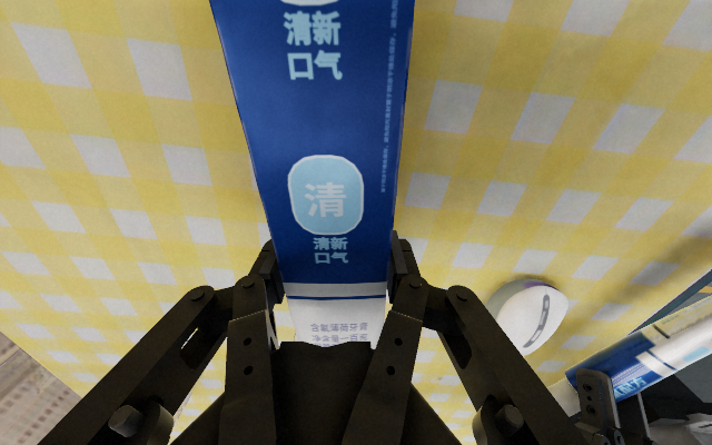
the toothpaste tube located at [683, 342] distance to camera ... 17.1 centimetres
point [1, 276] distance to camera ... 21.5 centimetres
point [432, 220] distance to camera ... 18.0 centimetres
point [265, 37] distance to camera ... 6.2 centimetres
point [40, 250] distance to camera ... 19.9 centimetres
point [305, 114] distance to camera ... 7.2 centimetres
